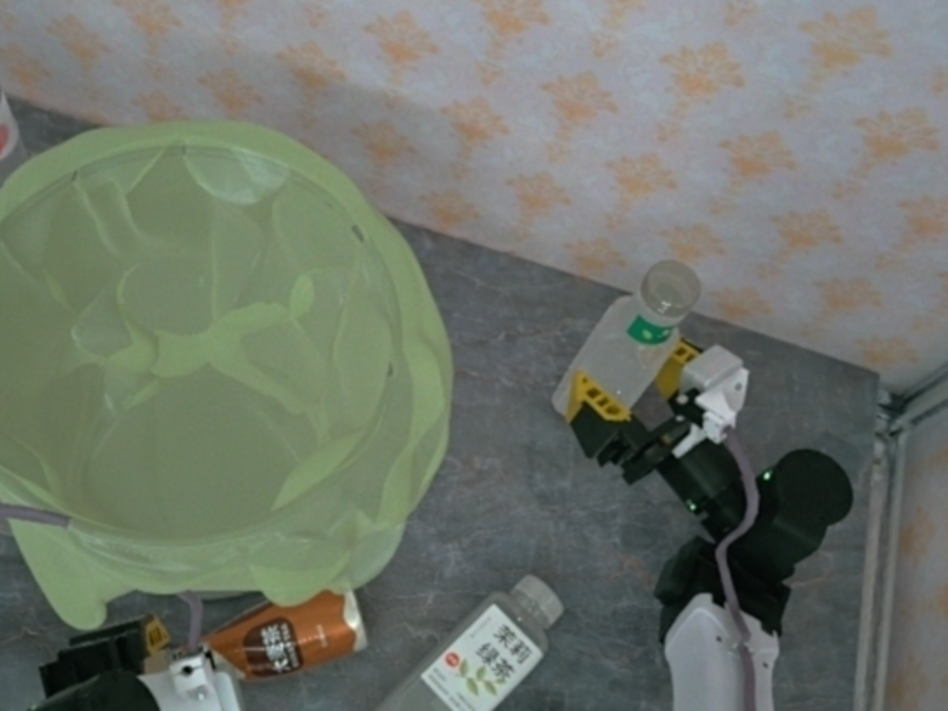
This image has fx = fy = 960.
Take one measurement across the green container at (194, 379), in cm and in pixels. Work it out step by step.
True size ≈ 28.7 cm
Edges: (164, 122), (218, 590)
Apparent size = sqrt((218 - 164)^2 + (590 - 122)^2) = 471 px
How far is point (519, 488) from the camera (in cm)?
83.3
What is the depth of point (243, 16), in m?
0.77
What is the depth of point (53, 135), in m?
0.92
